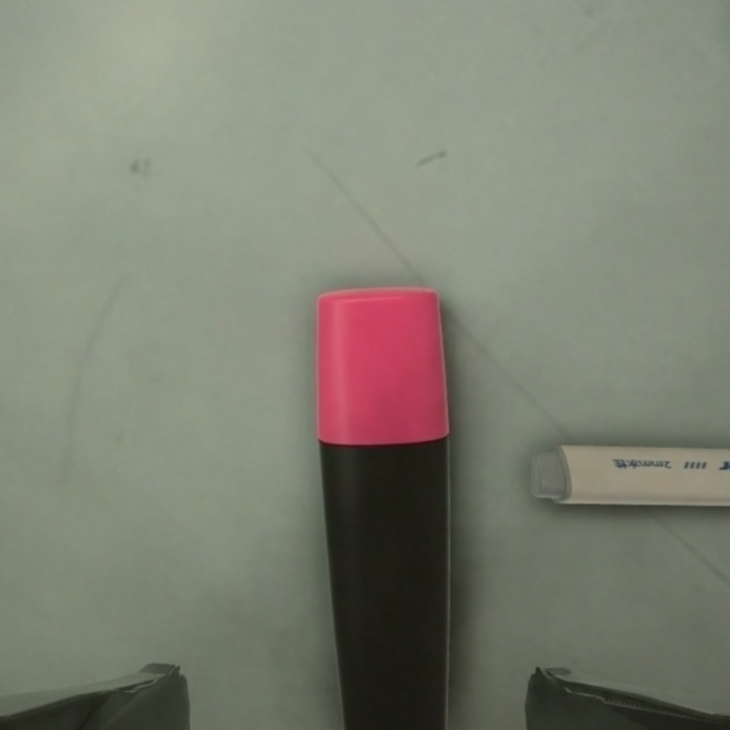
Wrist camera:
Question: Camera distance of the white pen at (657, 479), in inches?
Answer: 5.9 inches

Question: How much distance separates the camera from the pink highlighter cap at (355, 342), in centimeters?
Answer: 14.1 centimeters

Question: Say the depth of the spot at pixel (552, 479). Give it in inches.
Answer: 6.0 inches

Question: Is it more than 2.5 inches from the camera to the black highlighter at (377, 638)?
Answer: yes

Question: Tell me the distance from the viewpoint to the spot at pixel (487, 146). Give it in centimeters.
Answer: 15.0 centimeters

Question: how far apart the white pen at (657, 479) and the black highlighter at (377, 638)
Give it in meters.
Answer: 0.070 meters

